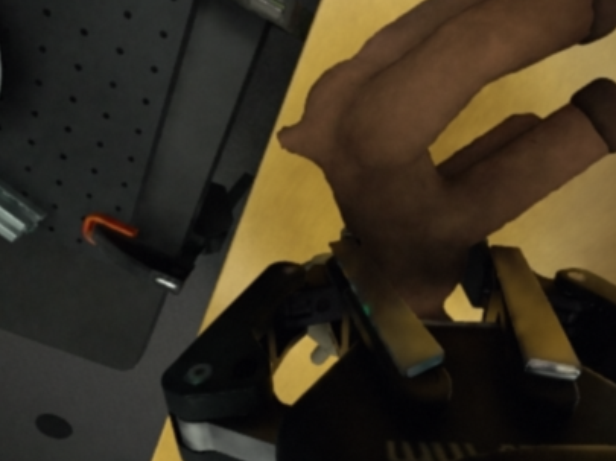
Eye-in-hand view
the brown toy animal near x=359, y=140 depth (from camera): 4.6 inches.
farther of the point at x=309, y=224 and the point at x=283, y=73: The point at x=283, y=73.
the point at x=266, y=114 camera distance: 48.3 inches.
the point at x=215, y=41 z distance from camera: 10.6 inches.
